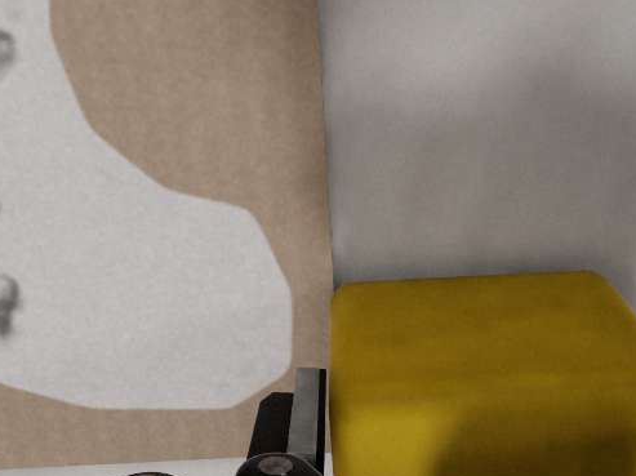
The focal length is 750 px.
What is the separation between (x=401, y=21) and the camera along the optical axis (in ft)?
0.550

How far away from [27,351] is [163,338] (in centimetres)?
3.6

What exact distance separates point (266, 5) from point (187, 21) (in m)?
0.018

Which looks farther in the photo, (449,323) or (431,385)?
(449,323)

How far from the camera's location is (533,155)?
17.8 cm

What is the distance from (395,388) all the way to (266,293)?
0.187 ft

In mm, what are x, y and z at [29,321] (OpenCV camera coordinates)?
(-74, 21, 194)

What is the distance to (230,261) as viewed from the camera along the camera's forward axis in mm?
187

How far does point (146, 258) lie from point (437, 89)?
0.082 metres

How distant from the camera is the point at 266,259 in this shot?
18.6 centimetres

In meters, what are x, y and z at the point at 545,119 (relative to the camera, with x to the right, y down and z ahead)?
(0.053, -0.028, 0.175)

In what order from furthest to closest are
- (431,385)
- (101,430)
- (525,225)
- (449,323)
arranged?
(101,430)
(525,225)
(449,323)
(431,385)

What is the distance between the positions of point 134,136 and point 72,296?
0.046 metres

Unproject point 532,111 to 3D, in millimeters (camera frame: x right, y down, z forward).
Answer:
(50, -30, 174)

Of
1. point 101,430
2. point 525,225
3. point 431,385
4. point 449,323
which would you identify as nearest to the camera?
point 431,385

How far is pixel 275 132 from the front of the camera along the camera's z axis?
0.174 metres

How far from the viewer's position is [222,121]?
0.570ft

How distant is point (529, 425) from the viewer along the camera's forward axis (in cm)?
14.1

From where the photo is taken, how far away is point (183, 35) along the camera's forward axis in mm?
167

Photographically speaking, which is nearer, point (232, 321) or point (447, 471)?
point (447, 471)

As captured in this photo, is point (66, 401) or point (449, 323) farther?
point (66, 401)

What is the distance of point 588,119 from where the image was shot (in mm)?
175
